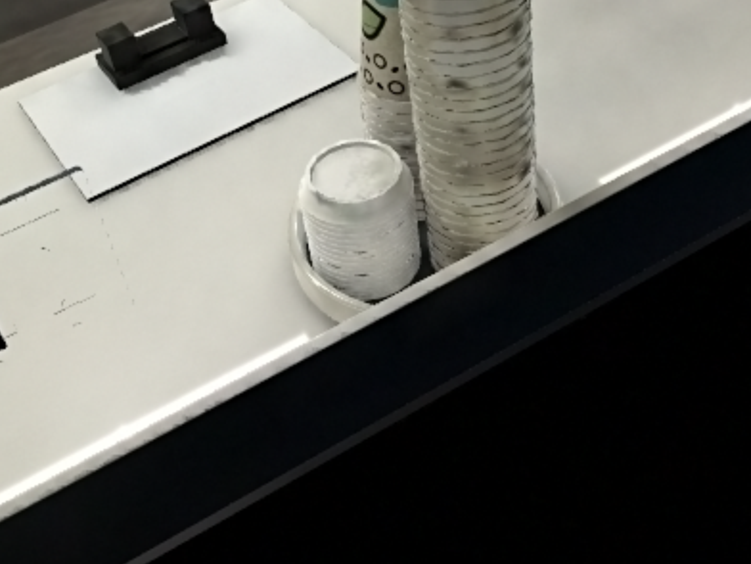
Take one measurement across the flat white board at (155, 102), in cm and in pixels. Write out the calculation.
Real size ≈ 30.7 cm
Opposite edges: (53, 151), (314, 27)
Apparent size = sqrt((314 - 53)^2 + (151 - 27)^2) = 289 px
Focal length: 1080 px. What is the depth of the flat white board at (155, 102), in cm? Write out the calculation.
Depth = focal length * real size / apparent size = 1080 * 30.7 / 289 = 114.7 cm
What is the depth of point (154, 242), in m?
0.96
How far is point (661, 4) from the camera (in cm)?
111.9
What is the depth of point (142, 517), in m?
0.71
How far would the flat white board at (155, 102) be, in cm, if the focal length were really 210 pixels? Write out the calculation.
Depth = focal length * real size / apparent size = 210 * 30.7 / 289 = 22.3 cm
